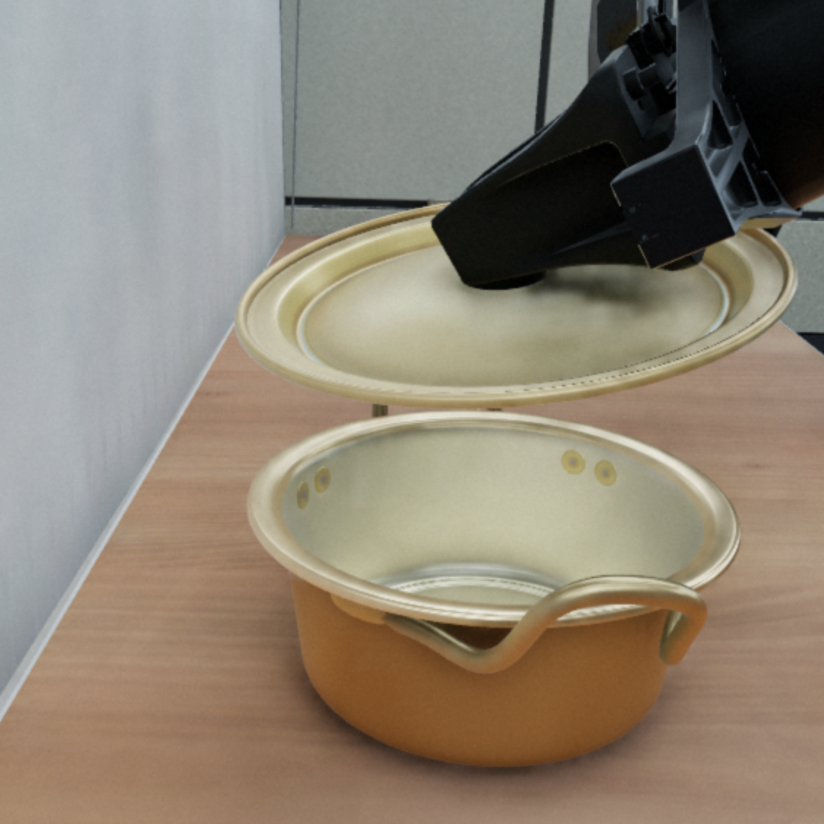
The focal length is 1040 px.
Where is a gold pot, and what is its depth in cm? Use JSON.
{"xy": [504, 537], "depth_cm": 44.0}
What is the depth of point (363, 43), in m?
1.075
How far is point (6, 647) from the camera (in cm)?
36.4
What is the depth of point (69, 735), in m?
0.339
